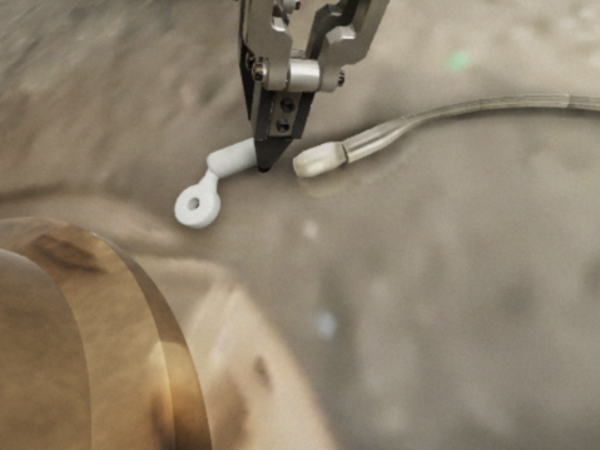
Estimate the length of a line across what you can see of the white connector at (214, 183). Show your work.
Actual size ≈ 5.5 cm
Opposite edges: (183, 224), (249, 139)
Apparent size = sqrt((249 - 183)^2 + (224 - 139)^2) = 108 px
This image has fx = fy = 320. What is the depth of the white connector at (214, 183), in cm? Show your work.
Distance from the camera = focal length * actual size / apparent size = 320 * 5.5 / 108 = 16.3 cm
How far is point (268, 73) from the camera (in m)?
0.093
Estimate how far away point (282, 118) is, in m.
0.122
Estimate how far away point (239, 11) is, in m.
0.090
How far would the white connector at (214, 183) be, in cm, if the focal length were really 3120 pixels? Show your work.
Distance from the camera = focal length * actual size / apparent size = 3120 * 5.5 / 108 = 158.9 cm
